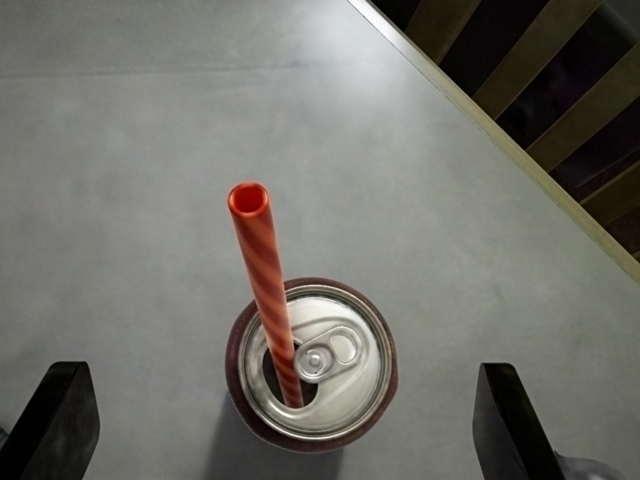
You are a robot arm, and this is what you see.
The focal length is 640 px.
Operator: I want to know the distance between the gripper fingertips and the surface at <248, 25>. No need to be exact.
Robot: 11 inches, roughly.
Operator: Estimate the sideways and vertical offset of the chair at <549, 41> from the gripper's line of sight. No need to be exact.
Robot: That's 6 inches to the right and 1 inch up.
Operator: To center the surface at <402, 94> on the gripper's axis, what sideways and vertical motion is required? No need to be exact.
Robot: About 2 inches to the right and 0 inches up.
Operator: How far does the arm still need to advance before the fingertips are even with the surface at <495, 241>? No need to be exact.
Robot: That'd be 8 inches.
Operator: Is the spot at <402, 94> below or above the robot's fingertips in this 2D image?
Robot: In the 2D image, the spot at <402, 94> is above the robot's fingertips.
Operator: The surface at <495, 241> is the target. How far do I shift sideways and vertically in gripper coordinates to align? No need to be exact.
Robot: Aligning the claw with the surface at <495, 241> in gripper coordinates takes 4 inches to the right and 3 inches down.
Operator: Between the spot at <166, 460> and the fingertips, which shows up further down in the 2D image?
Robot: In the 2D image, the spot at <166, 460> appears further down.
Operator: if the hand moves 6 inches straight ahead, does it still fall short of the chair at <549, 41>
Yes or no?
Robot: yes
